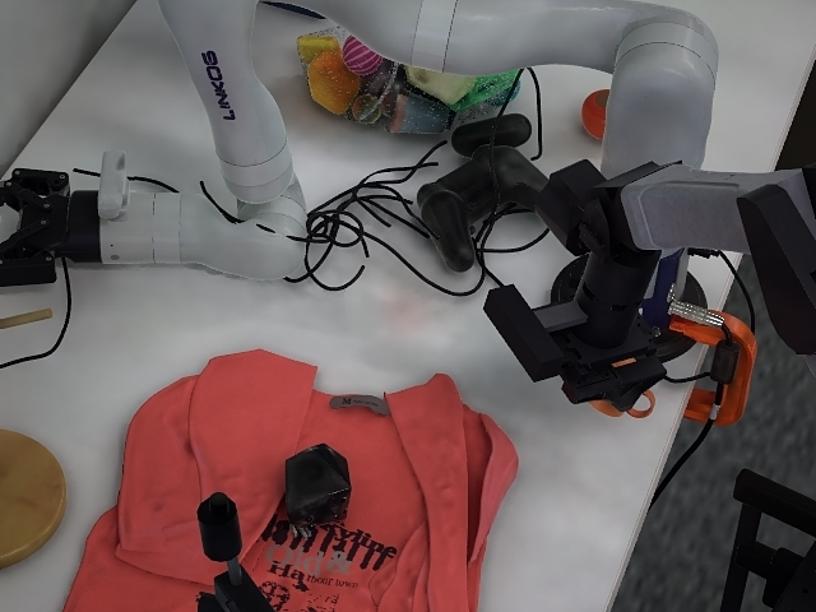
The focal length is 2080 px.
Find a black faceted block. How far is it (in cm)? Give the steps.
Location: (310, 497)
Edge pixels: (310, 447), (323, 525)
Size in the image = √((323 − 310)² + (525 − 447)²) = 79 px
Physical size ≈ 7.1 cm
Distance from the camera = focal length × physical size / size in the image = 2080 × 7.1 / 79 = 186.9 cm
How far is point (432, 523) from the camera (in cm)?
187.2
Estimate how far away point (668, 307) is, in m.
2.04
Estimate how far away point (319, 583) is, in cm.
184.8
